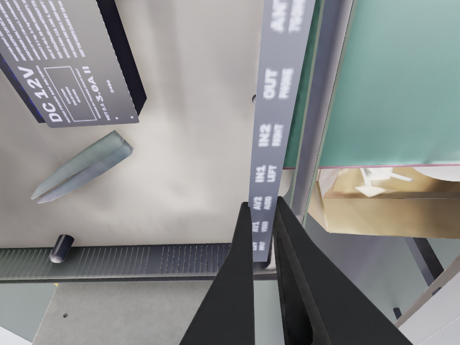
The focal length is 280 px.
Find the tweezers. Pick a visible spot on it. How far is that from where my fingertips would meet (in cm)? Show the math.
Where the fingertips would meet: at (261, 207), depth ≈ 13.1 cm
Tweezers: at (91, 166), depth ≈ 19.0 cm
Forward = object depth − fingertip depth = 19.0 − 13.1 = 5.9 cm
Right of the fingertips ≈ -10.7 cm
Down from the fingertips ≈ -2.0 cm
Distance = √(forward² + right² + down²) = √(5.9² + (-10.7)² + (-2.0)²) = 12.4 cm
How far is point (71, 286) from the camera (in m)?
0.279
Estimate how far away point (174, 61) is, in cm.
14.7
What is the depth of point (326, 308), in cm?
7.2
